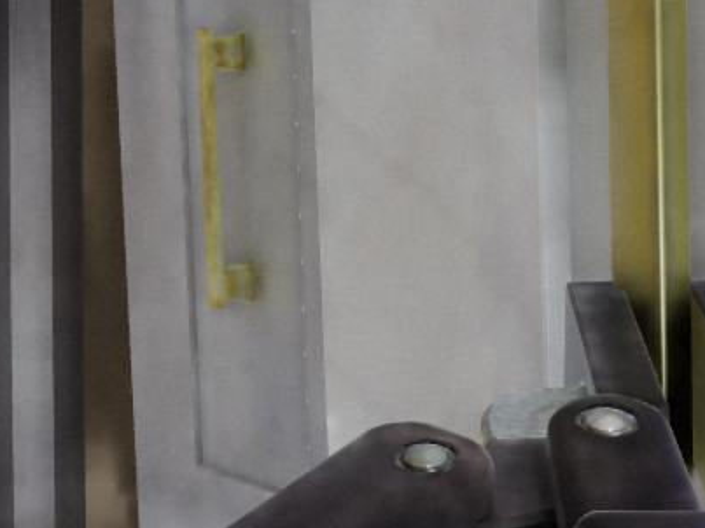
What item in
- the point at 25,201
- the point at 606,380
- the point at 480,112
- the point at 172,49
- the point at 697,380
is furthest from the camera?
the point at 25,201

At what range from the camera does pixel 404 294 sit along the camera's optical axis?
0.229 meters

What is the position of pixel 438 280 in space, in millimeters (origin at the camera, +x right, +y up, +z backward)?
(15, -3, -222)

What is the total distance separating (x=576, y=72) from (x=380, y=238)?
0.052m

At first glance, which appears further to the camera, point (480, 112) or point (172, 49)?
point (172, 49)

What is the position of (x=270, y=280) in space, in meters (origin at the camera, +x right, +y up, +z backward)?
(-0.046, -0.009, -0.723)

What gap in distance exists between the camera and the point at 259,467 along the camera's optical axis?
2.454 ft

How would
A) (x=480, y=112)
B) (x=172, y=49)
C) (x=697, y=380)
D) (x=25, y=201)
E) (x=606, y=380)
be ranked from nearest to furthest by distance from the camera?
1. (x=606, y=380)
2. (x=697, y=380)
3. (x=480, y=112)
4. (x=172, y=49)
5. (x=25, y=201)

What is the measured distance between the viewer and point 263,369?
2.416ft

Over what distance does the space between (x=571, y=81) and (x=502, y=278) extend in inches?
1.33

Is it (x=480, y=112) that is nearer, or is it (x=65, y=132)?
(x=480, y=112)

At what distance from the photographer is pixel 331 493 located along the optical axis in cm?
11.4

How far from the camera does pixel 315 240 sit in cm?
67.9

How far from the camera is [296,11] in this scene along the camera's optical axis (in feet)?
2.216

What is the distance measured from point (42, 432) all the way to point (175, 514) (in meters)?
0.174

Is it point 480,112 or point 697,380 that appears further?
point 480,112

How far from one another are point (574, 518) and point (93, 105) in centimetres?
89.6

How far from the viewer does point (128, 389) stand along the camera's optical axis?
1.000 m

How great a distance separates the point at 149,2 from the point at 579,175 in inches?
24.84

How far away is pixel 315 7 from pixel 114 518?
814 millimetres

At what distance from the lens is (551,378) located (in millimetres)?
204

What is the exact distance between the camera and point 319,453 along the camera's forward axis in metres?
0.693

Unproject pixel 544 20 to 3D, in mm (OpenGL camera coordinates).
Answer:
(30, 38, -199)
